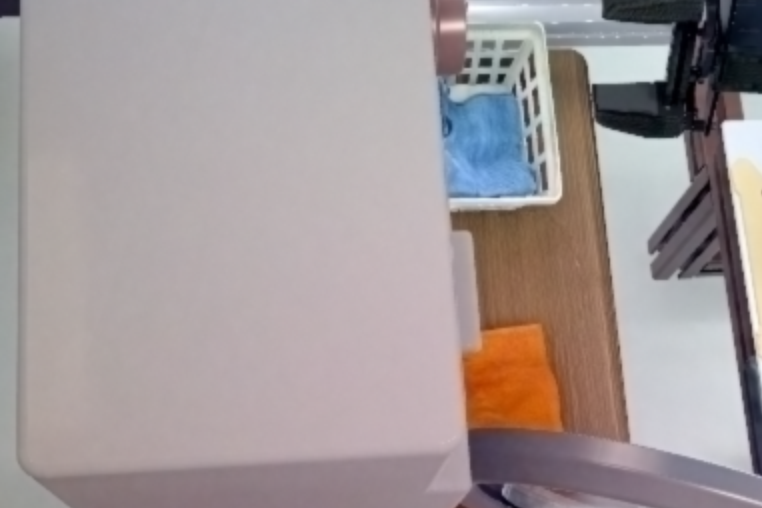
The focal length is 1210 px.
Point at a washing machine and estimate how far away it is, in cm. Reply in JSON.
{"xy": [257, 317], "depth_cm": 40.4}
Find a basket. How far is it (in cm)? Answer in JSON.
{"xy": [515, 33], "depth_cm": 92.9}
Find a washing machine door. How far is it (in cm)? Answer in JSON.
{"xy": [517, 493], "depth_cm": 72.4}
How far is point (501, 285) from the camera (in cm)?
93.2
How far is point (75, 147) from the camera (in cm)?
40.8
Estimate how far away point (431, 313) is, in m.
0.41
